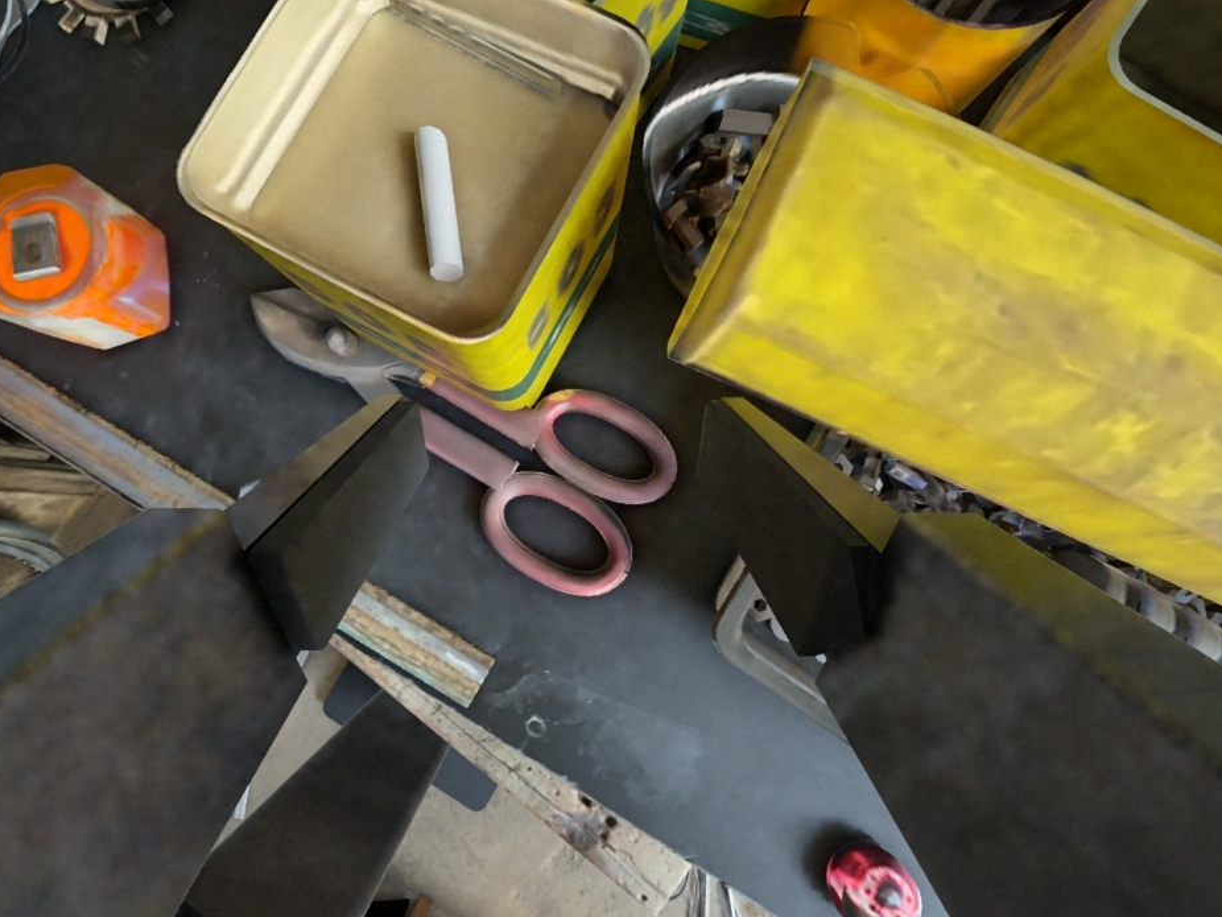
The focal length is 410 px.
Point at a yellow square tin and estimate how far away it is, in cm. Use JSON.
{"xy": [543, 352], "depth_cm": 20.0}
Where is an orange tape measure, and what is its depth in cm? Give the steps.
Pixel: (56, 263)
Opposite edges: (50, 335), (93, 183)
Span in pixels = sqrt((93 - 50)**2 + (335 - 183)**2) = 158 px
Actual span ~ 8.6 cm
Distance from the camera = focal length * actual span / span in pixels = 410 * 8.6 / 158 = 22.3 cm
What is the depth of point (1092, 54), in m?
0.174
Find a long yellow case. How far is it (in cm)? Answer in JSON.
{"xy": [954, 247], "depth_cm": 10.8}
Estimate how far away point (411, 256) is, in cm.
16.1
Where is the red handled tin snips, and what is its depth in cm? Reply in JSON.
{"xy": [277, 314], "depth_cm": 24.0}
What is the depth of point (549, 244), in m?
0.134
